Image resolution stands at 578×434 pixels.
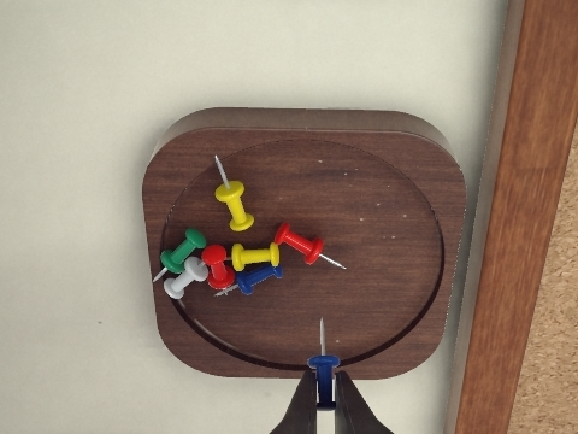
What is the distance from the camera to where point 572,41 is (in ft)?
0.54

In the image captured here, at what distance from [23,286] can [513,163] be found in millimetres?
157

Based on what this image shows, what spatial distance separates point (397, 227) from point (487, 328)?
0.04 metres

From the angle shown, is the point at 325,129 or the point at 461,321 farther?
the point at 461,321

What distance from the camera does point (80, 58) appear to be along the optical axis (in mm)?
185

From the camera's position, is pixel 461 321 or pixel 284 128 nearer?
pixel 284 128

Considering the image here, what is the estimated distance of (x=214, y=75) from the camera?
187mm

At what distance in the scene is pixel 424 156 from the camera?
0.600 feet

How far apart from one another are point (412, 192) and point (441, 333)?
2.00 inches

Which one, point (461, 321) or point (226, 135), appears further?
point (461, 321)

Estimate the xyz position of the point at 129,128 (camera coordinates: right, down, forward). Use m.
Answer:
(-0.045, -0.025, 0.196)

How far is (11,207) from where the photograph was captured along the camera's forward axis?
0.21 meters

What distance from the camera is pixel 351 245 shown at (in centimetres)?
20.2

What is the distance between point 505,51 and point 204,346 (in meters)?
0.12

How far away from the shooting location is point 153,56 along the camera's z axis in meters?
0.18

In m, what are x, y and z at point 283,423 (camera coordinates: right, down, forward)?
(-0.001, 0.042, 0.143)

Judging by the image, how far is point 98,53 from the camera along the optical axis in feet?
0.61
